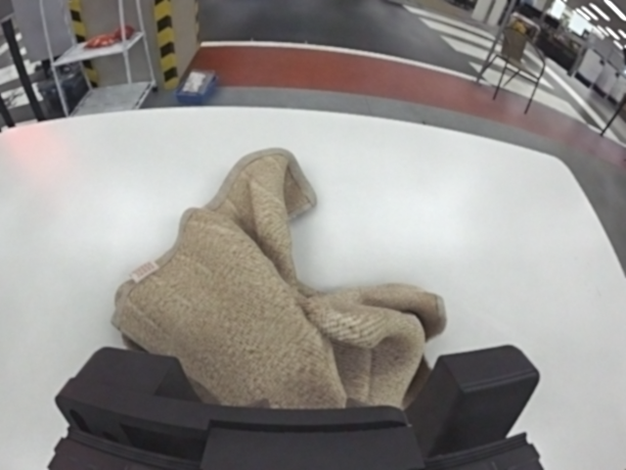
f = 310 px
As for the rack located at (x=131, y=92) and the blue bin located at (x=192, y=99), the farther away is the blue bin.
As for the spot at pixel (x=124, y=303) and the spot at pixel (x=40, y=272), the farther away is the spot at pixel (x=40, y=272).
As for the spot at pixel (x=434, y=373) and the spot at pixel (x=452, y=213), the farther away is the spot at pixel (x=452, y=213).
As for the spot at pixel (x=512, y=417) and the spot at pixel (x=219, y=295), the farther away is the spot at pixel (x=219, y=295).
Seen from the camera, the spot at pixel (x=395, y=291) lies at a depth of 240 millimeters.
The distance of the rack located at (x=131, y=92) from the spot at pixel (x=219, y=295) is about 1779 millimeters.
